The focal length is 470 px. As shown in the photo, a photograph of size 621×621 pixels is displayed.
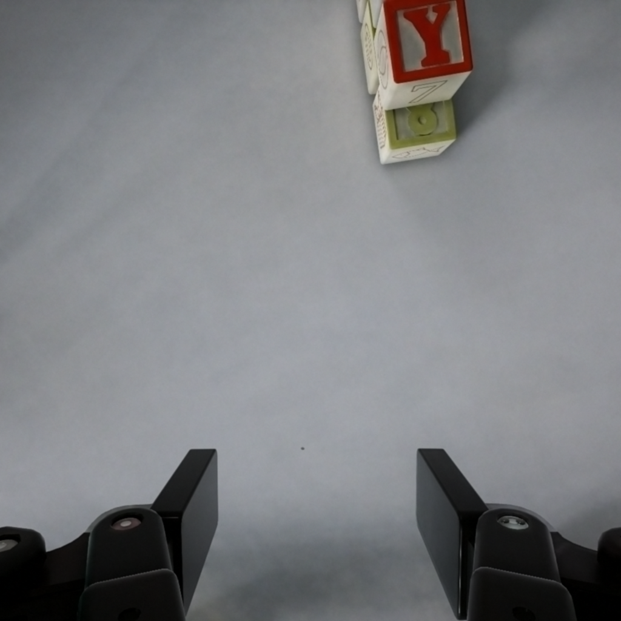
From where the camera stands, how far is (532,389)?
0.246 metres

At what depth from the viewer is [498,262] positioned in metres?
0.240

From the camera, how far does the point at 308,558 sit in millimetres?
257

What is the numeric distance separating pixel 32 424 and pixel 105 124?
0.530 ft

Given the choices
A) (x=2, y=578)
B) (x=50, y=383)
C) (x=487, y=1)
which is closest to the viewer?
(x=2, y=578)

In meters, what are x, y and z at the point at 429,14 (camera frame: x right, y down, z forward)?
(0.044, -0.108, 0.173)

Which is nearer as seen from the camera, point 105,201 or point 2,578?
point 2,578

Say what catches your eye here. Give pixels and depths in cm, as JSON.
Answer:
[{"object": "letter block", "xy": [396, 144], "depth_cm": 20.6}]

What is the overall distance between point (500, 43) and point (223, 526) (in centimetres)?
28.4

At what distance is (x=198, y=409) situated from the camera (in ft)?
0.822

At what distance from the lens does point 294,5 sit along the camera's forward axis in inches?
9.10

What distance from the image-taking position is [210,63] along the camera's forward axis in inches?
9.23

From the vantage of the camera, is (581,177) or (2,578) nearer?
(2,578)

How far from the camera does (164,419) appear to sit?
9.90 inches

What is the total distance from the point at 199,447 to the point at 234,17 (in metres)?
0.218

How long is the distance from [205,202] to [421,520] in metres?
0.180

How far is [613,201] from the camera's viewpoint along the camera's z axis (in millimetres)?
237

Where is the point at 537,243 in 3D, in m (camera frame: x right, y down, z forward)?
(0.114, -0.034, 0.239)
